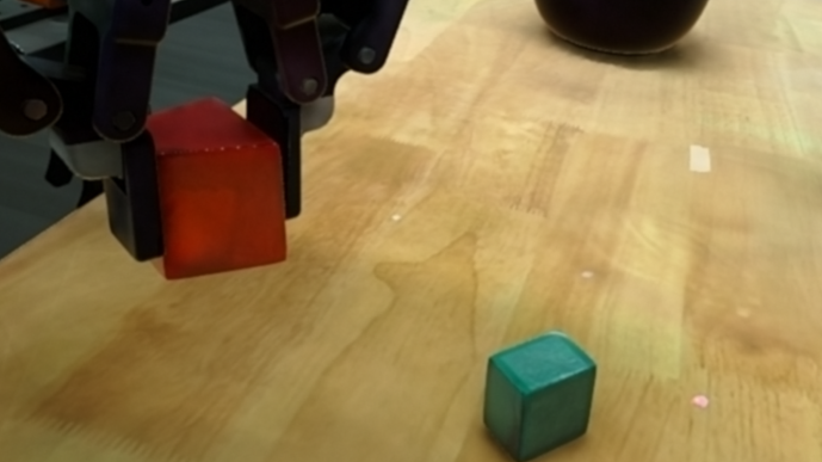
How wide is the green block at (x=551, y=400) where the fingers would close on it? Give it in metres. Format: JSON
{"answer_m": 0.048}
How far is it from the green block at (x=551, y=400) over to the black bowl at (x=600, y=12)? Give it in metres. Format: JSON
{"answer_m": 0.449}
